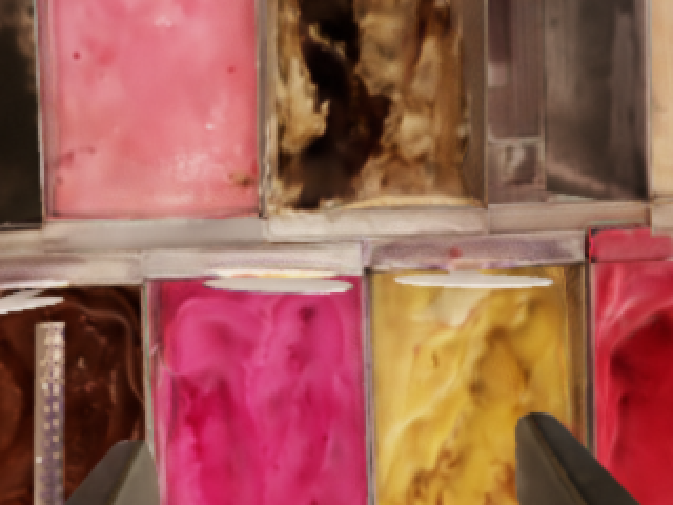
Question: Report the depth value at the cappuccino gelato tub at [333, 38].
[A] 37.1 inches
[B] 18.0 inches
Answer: B

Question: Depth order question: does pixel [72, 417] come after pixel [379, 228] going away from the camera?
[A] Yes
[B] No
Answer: A

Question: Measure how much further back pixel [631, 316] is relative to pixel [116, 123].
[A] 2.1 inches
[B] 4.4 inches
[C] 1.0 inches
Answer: A

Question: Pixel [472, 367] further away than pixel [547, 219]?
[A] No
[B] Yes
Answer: B

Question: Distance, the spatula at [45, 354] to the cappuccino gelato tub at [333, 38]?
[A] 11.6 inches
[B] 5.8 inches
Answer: A

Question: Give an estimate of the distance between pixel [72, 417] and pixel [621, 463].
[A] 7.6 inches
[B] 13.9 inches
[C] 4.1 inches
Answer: B

